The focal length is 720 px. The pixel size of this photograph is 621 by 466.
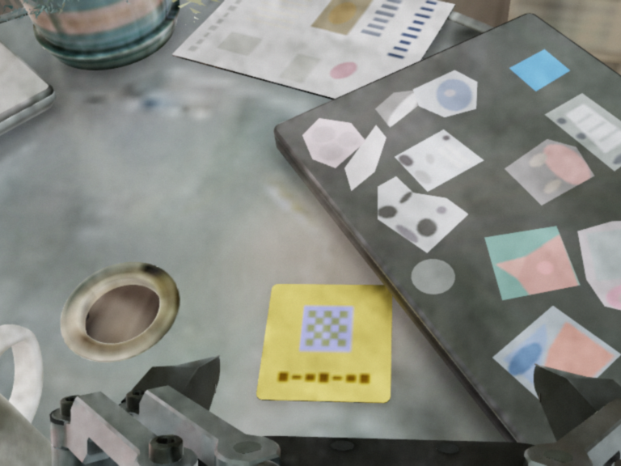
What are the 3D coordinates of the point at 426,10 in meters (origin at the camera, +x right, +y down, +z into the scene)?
(0.104, -0.199, 0.643)

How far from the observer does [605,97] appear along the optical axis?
20.10 inches

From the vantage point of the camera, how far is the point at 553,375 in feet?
0.650

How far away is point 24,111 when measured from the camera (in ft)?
1.915

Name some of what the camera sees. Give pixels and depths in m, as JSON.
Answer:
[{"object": "small yellow card", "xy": [320, 336], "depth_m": 0.441}, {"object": "round ring", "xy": [129, 273], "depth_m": 0.488}]

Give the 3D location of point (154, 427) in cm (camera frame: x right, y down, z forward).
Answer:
(-3.1, 3.9, 14.5)

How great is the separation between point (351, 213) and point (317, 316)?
71 millimetres

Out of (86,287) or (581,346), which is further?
(86,287)

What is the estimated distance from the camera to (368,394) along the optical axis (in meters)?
0.414

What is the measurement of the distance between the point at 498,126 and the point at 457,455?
0.402 meters

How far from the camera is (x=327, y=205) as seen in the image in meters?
0.487

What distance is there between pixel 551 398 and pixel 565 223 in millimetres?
266

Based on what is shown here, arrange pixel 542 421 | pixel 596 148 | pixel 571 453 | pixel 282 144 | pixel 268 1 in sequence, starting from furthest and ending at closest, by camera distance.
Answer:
pixel 268 1 → pixel 282 144 → pixel 596 148 → pixel 542 421 → pixel 571 453

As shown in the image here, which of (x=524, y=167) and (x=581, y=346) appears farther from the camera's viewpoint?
(x=524, y=167)

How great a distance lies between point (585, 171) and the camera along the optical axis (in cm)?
46.8

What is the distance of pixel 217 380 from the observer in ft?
0.723

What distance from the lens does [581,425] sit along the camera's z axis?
0.132 metres

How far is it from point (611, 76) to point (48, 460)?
45.0 centimetres
